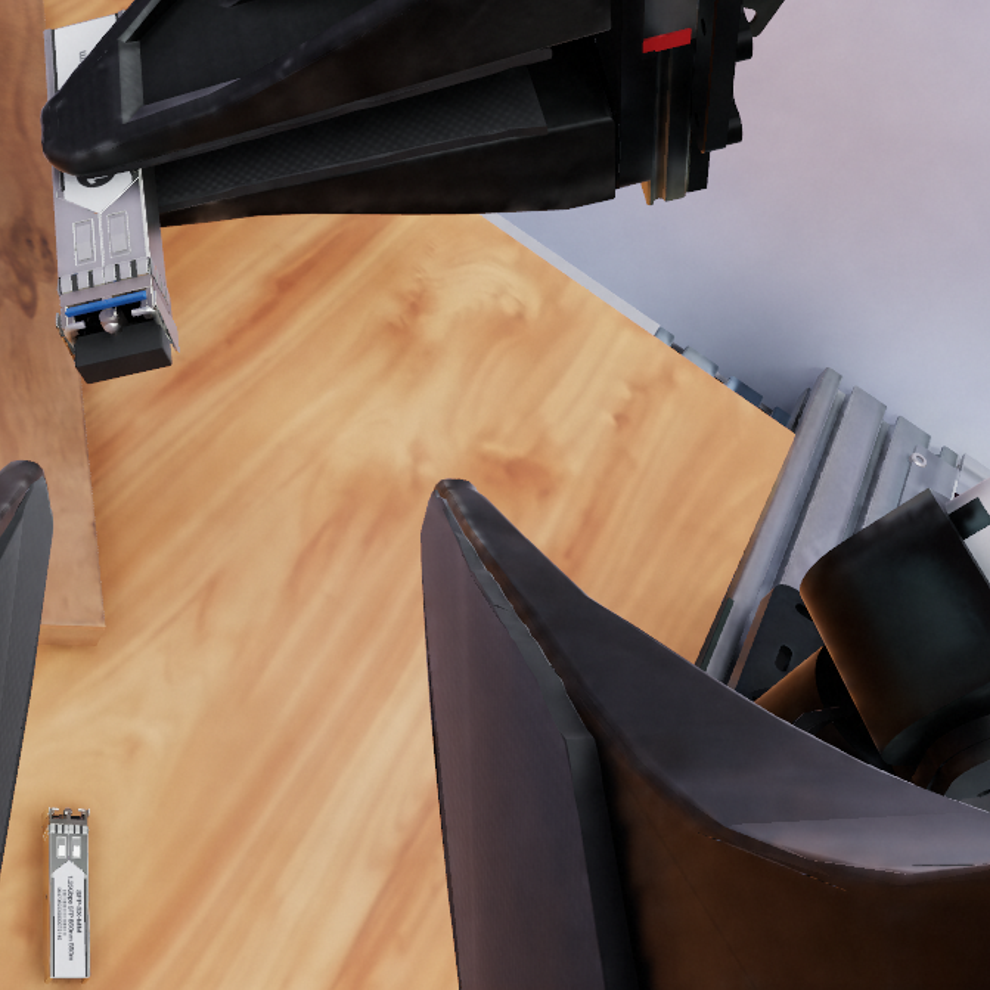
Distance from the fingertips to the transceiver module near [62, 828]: 35 cm.
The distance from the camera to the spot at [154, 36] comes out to 20 cm.
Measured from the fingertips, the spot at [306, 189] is 7 cm away.
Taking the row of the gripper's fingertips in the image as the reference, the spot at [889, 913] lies below it.
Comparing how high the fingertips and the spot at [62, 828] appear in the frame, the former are higher.
